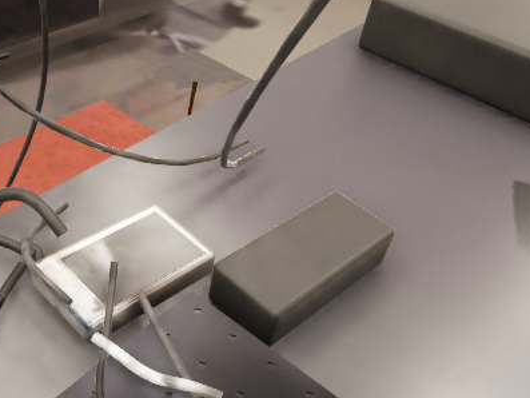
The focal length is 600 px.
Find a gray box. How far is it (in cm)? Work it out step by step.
Pixel: (321, 271)
Edges: (273, 227), (329, 301)
Size in pixels = √((329 - 273)² + (301 - 227)²) = 93 px
Real size ≈ 5.6 cm
Distance = focal length × real size / size in pixels = 600 × 5.6 / 93 = 36.1 cm
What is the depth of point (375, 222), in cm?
37.6
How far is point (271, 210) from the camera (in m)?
0.42
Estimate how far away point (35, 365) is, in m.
0.32
